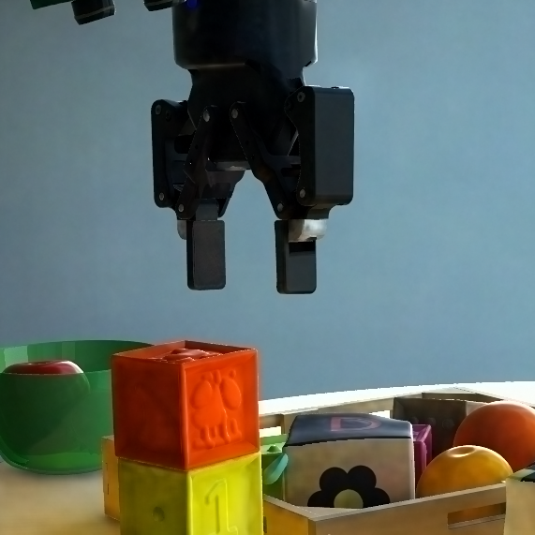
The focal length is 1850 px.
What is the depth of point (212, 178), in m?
0.998
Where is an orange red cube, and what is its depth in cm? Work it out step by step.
Position in the image: (160, 390)
Edge pixels: (112, 407), (258, 403)
Span in pixels = √((258 - 112)² + (407 - 403)²) = 146 px
True span ≈ 7.5 cm
Distance from the camera = focal length × true span / span in pixels = 1850 × 7.5 / 146 = 95.0 cm
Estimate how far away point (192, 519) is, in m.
0.927
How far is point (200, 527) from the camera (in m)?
0.933
